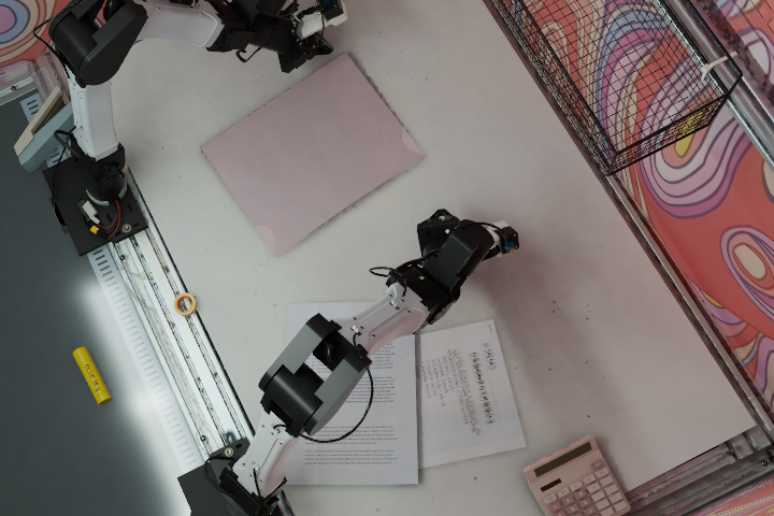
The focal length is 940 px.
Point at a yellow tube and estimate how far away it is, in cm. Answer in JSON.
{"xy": [88, 373], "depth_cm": 155.1}
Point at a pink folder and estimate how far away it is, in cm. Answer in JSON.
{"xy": [341, 141], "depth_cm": 161.8}
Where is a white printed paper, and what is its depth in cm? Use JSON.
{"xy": [474, 414], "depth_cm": 147.9}
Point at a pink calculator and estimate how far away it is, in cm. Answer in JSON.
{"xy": [584, 504], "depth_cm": 140.9}
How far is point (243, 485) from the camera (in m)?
1.337
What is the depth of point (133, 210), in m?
1.633
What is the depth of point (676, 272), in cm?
154.4
